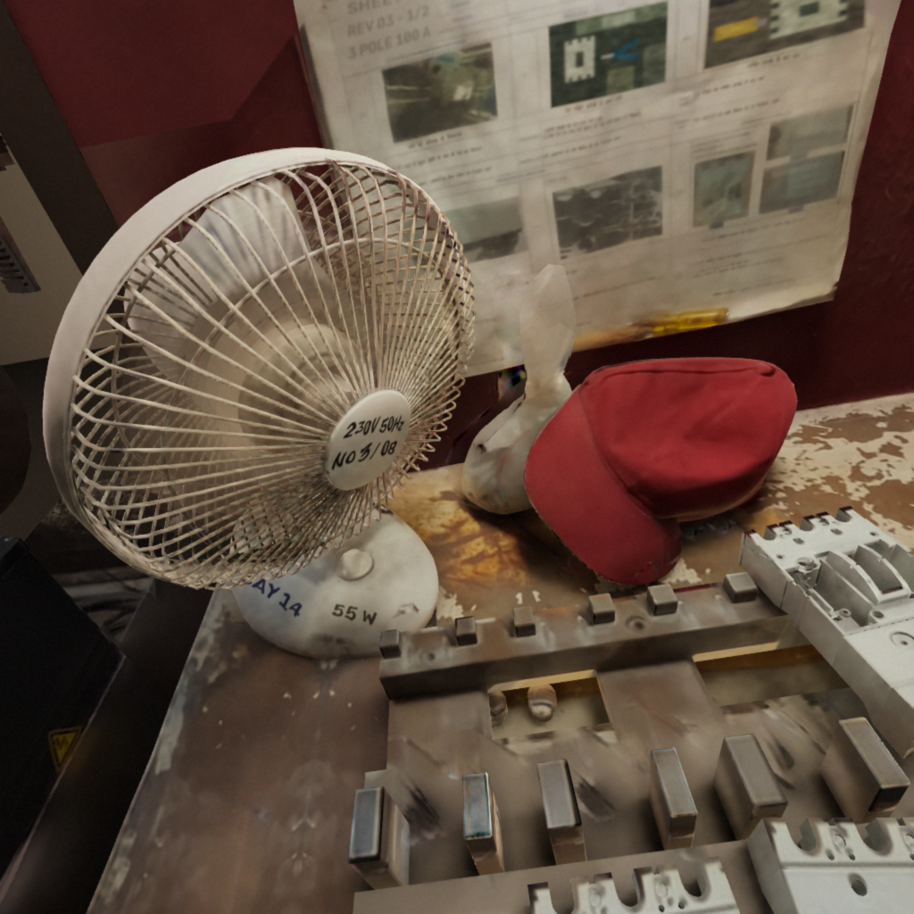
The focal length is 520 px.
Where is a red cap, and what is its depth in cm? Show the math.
Position in the image: (724, 434)
Edge pixels: (559, 539), (752, 359)
Size in the image = sqrt((752 - 559)**2 + (539 - 359)**2) = 264 px
Physical size ~ 22.2 cm
Depth = focal length * physical size / size in the image = 520 * 22.2 / 264 = 43.7 cm
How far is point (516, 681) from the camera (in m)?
0.342
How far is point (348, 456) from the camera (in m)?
0.286
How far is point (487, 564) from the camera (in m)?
0.483
